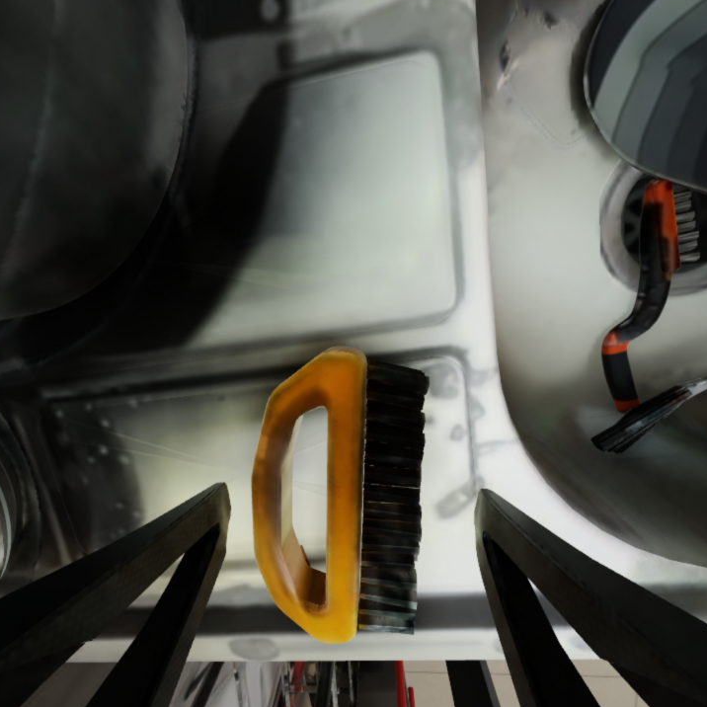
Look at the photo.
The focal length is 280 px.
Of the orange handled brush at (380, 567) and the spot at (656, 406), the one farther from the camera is the spot at (656, 406).
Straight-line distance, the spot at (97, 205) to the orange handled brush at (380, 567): fifteen centimetres.
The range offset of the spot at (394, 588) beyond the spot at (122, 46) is four centimetres.
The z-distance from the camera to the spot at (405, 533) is ten centimetres.
